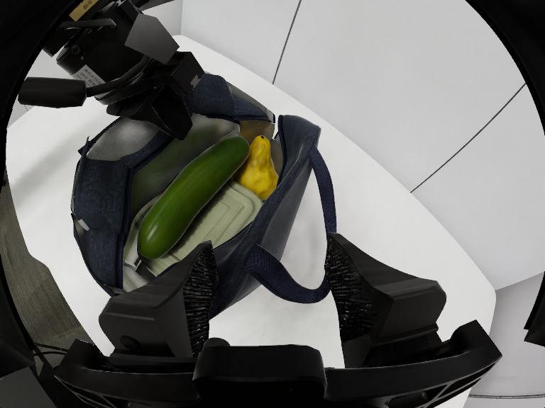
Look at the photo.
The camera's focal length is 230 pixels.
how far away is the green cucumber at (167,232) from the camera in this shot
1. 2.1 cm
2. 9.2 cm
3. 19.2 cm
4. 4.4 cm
3
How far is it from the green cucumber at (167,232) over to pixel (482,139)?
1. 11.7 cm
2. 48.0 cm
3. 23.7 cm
2
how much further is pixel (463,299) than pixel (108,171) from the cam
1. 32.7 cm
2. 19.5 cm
2
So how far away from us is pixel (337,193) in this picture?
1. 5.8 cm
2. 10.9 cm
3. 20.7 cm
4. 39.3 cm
4
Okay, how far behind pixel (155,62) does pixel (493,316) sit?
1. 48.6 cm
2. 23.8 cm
2
